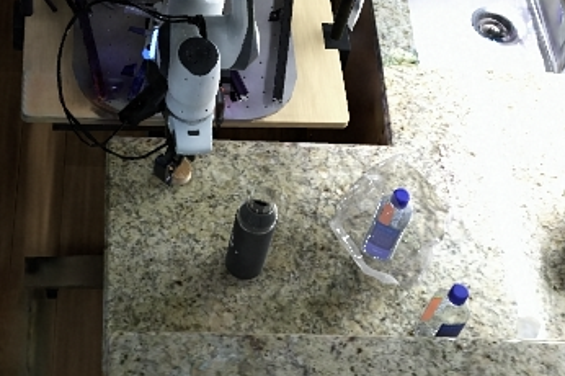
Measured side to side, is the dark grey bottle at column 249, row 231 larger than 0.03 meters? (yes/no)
yes
